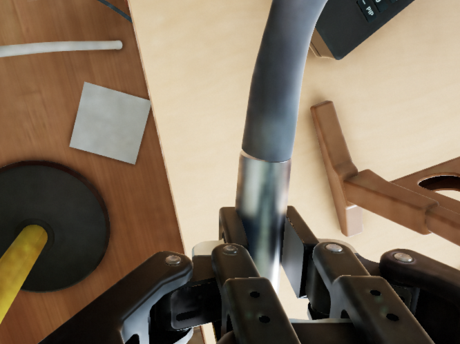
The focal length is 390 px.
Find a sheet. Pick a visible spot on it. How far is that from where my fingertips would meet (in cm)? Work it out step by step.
Where the fingertips would meet: at (255, 227), depth ≈ 17.0 cm
Sheet: at (99, 134), depth ≈ 96.0 cm
Ahead = object depth - fingertip depth = 96.0 - 17.0 = 79.0 cm
Right of the fingertips ≈ -22.7 cm
Down from the fingertips ≈ -14.1 cm
Straight-line distance = √(ahead² + right² + down²) = √(79.0² + (-22.7)² + (-14.1)²) = 83.4 cm
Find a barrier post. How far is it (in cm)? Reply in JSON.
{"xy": [26, 233], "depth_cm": 89.0}
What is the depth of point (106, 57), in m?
0.925
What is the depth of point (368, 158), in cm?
26.1
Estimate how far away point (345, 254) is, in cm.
11.9
